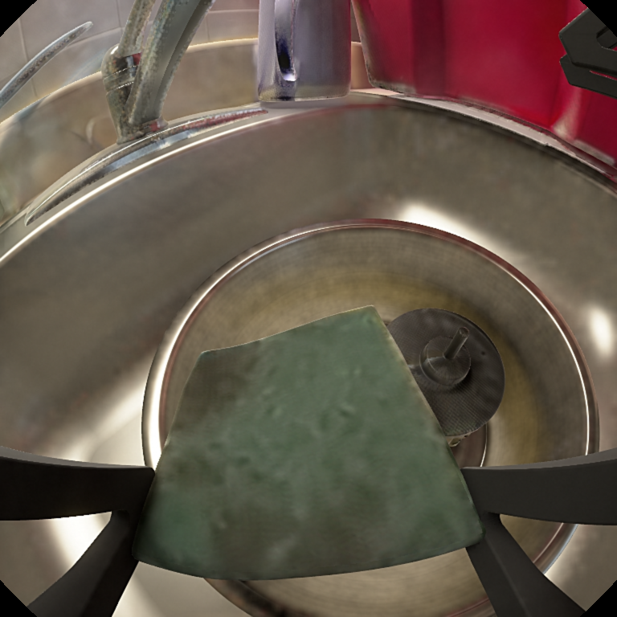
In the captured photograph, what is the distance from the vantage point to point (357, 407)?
79 mm

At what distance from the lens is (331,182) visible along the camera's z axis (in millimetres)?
302

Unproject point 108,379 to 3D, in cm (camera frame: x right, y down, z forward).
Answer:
(-17.1, 6.1, 19.5)

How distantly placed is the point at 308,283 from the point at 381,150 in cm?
21.4

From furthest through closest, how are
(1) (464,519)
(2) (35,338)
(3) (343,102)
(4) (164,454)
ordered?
(3) (343,102)
(2) (35,338)
(4) (164,454)
(1) (464,519)

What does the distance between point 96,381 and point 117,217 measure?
0.452 feet

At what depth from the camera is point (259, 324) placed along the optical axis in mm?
199

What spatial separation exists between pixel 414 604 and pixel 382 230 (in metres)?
0.224

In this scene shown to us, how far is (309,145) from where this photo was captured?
0.254m

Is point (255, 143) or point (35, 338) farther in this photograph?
point (255, 143)

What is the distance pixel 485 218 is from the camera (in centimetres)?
27.3

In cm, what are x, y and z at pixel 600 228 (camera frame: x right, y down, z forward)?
(29.6, -8.1, 16.8)

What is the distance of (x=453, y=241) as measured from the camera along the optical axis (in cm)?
18.5

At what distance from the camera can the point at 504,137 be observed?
0.206 metres

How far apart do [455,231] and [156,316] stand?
13.15 inches

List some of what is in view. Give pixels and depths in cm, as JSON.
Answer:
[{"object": "sink faucet", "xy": [123, 60], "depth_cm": 12.0}]

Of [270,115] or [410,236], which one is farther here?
[270,115]

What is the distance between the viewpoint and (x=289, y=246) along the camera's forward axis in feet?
0.636
